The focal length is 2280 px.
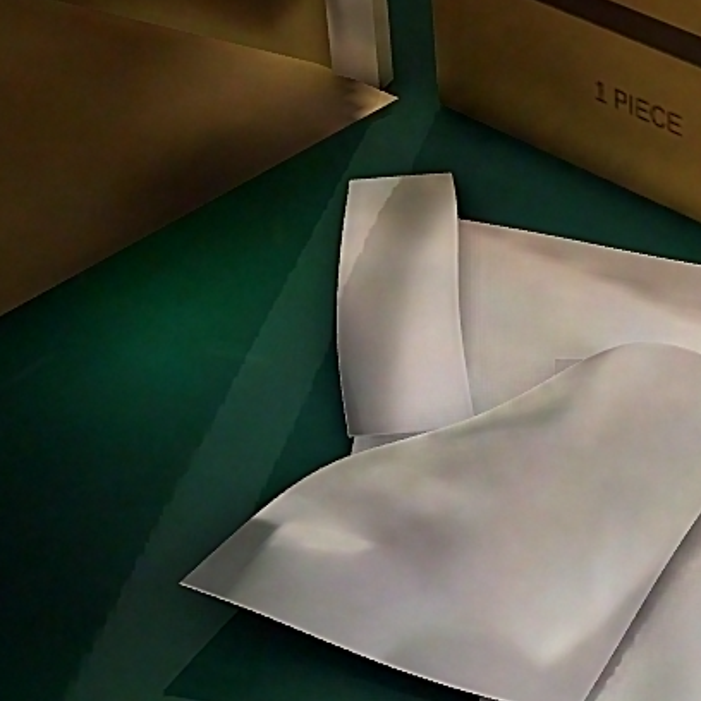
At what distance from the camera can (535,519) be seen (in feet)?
2.014

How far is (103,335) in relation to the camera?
725 mm

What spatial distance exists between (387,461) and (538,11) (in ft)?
0.619

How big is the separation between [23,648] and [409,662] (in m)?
0.108

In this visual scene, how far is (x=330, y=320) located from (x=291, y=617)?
14.7 centimetres

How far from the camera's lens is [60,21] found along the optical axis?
0.879m

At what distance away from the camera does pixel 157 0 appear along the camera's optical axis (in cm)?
86.4

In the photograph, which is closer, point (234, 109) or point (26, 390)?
point (26, 390)

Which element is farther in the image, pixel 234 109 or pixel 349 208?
pixel 234 109

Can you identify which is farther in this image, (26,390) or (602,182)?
(602,182)

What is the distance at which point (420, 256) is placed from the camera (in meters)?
0.729

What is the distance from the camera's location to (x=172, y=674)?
1.989ft

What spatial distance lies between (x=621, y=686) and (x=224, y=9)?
1.189 ft

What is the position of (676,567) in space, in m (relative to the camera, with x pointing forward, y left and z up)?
(0.605, -0.087, -0.058)

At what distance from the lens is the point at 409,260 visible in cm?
72.8

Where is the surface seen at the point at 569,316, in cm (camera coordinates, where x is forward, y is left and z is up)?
(71.2, -6.9, 1.0)

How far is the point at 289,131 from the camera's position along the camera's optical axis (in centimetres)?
80.5
